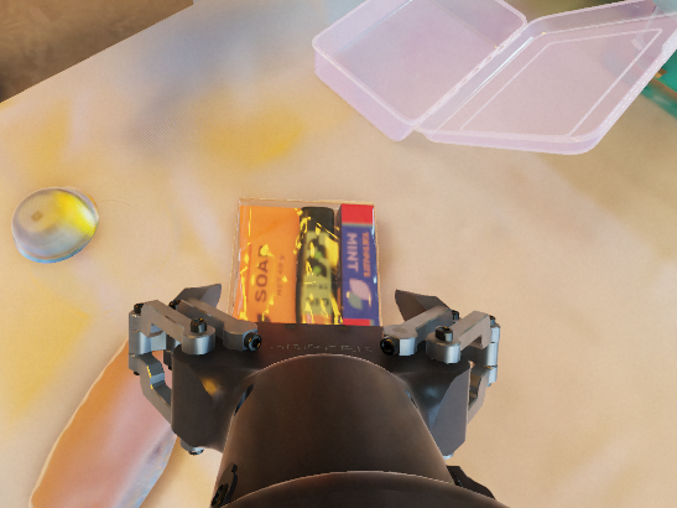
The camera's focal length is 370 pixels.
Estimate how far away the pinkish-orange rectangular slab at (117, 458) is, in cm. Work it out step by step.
Physical span ~ 5.9 cm
Edge pixels: (66, 425), (154, 483)
Apparent span = sqrt((154 - 66)**2 + (483 - 425)**2) = 105 px
Distance from the camera = focal length * physical span / apparent span = 370 * 5.9 / 105 = 20.8 cm
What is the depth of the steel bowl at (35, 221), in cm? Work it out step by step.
Physical span ~ 5.1 cm
Edge pixels: (50, 187), (60, 261)
Apparent span = sqrt((60 - 50)**2 + (261 - 187)**2) = 75 px
Distance from the camera = focal length * physical span / apparent span = 370 * 5.1 / 75 = 25.2 cm
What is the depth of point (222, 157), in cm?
28.6
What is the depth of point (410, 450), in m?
0.061
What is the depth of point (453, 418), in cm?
10.6
